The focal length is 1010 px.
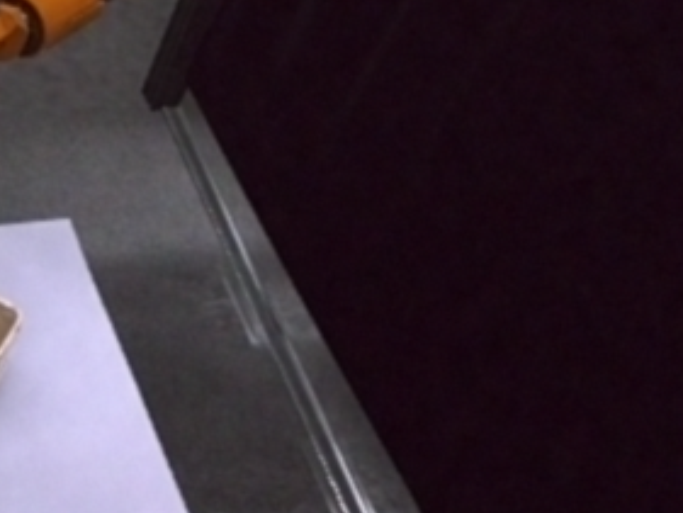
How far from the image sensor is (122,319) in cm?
212.2

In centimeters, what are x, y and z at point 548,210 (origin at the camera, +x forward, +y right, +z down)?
(175.4, 33.1, -7.4)

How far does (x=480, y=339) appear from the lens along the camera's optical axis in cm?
186.4

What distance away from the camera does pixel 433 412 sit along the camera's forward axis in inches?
76.85

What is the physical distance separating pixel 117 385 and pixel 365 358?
0.913 metres

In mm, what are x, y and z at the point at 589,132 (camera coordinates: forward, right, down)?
(1690, 380, -193)

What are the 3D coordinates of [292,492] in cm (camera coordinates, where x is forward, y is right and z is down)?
(204.3, -10.2, 47.8)

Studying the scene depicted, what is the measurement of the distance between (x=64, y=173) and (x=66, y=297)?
109.6cm

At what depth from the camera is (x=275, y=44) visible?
7.420ft

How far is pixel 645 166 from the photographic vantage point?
1595mm

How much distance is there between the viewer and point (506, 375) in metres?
1.800

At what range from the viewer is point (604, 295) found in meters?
1.646

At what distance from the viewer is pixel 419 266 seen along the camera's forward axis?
1951 millimetres

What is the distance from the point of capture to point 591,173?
1.681m
